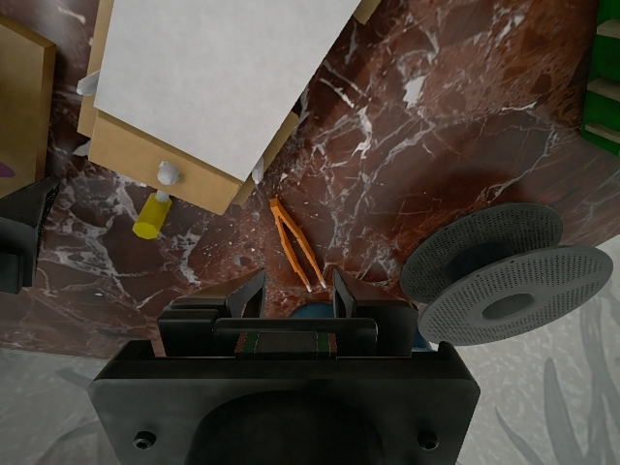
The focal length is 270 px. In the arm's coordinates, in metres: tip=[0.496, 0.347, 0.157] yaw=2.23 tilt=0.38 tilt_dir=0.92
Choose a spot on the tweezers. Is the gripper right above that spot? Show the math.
Tweezers: at (277, 209)
Spot straight below the gripper: (291, 187)
Offset right in the picture ≈ -0.014 m
Offset up in the picture ≈ -0.012 m
Picture right, in the arm's axes = (cos(yaw), sin(yaw)) = (cos(2.23), sin(2.23)) = (-0.612, 0.790)
Picture up, in the arm's axes = (-sin(yaw), cos(yaw)) = (-0.790, -0.612)
Move = offset right × picture right + offset up × picture up = -0.014 × (-0.612, 0.790) + (-0.012) × (-0.790, -0.612) = (0.018, -0.004) m
Target = tip + move = (0.496, 0.347) + (0.018, -0.004) = (0.514, 0.343) m
Distance to move = √(0.018² + (-0.004)²) = 0.018 m
Lined up (within 0.02 m)? 0.018 < 0.02, so yes
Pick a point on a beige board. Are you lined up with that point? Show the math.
Beige board: at (605, 83)
Spot straight below the gripper: (291, 187)
Offset right in the picture ≈ 0.222 m
Offset up in the picture ≈ 0.085 m
Picture right, in the arm's axes = (cos(yaw), sin(yaw)) = (cos(2.23), sin(2.23)) = (-0.612, 0.790)
Picture up, in the arm's axes = (-sin(yaw), cos(yaw)) = (-0.790, -0.612)
Move = offset right × picture right + offset up × picture up = 0.222 × (-0.612, 0.790) + 0.085 × (-0.790, -0.612) = (-0.203, 0.123) m
Target = tip + move = (0.496, 0.347) + (-0.203, 0.123) = (0.293, 0.470) m
Distance to move = √((-0.203)² + 0.123²) = 0.237 m
Lined up (within 0.02 m)? 0.237 ≥ 0.02, so no
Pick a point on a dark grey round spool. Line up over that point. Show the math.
Dark grey round spool: at (480, 277)
Spot straight below the gripper: (291, 187)
Offset right in the picture ≈ 0.171 m
Offset up in the picture ≈ -0.067 m
Picture right, in the arm's axes = (cos(yaw), sin(yaw)) = (cos(2.23), sin(2.23)) = (-0.612, 0.790)
Picture up, in the arm's axes = (-sin(yaw), cos(yaw)) = (-0.790, -0.612)
Move = offset right × picture right + offset up × picture up = 0.171 × (-0.612, 0.790) + (-0.067) × (-0.790, -0.612) = (-0.052, 0.176) m
Target = tip + move = (0.496, 0.347) + (-0.052, 0.176) = (0.444, 0.523) m
Distance to move = √((-0.052)² + 0.176²) = 0.184 m
Already lined up (within 0.02 m)? 0.184 ≥ 0.02, so no
